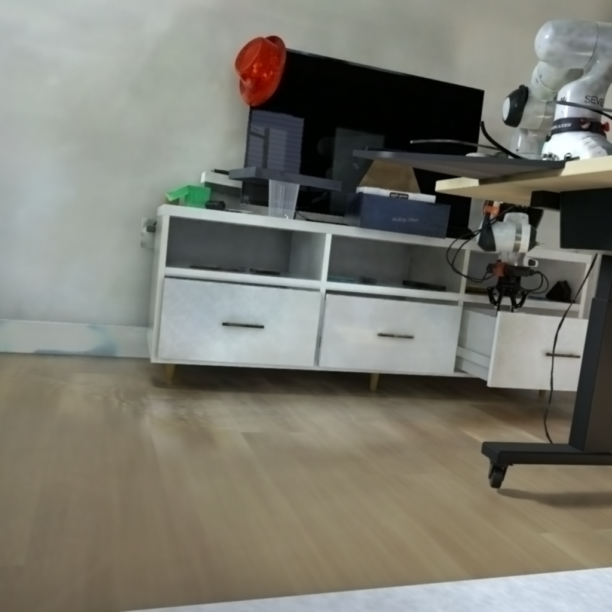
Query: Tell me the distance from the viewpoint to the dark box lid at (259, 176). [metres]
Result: The distance between the lens and the dark box lid at (259, 176) is 1.92 m.
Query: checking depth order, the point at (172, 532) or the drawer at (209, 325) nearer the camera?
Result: Weighing the point at (172, 532) against the drawer at (209, 325) for camera distance, the nearer is the point at (172, 532).
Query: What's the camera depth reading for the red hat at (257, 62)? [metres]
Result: The red hat at (257, 62) sits 2.10 m from the camera.
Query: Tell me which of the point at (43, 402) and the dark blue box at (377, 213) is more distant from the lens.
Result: Of the pair the point at (43, 402) and the dark blue box at (377, 213), the one farther out is the dark blue box at (377, 213).
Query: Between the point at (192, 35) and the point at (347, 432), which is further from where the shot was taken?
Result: From the camera's viewpoint, the farther of the point at (347, 432) and the point at (192, 35) is the point at (192, 35).
